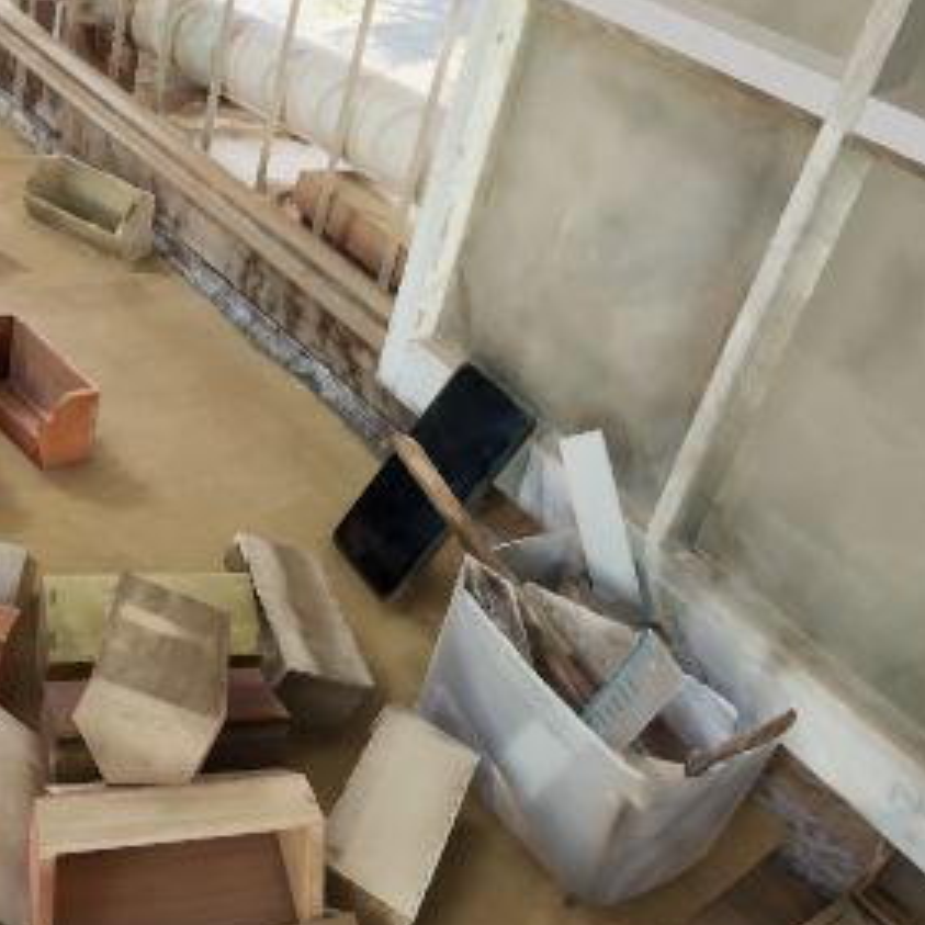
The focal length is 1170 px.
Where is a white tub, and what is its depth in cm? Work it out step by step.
Position in the image: (656, 834)
Opposite edges: (424, 676), (716, 832)
Apparent span = √((716 − 424)² + (832 − 676)²) = 331 px
Real span ≈ 18.5 cm
Distance from the camera = focal length × real span ÷ apparent span = 1170 × 18.5 ÷ 331 = 65.4 cm
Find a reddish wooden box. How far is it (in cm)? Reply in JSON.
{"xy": [44, 409], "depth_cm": 89.0}
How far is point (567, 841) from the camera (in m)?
0.622
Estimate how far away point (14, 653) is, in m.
0.671
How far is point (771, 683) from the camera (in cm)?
64.7
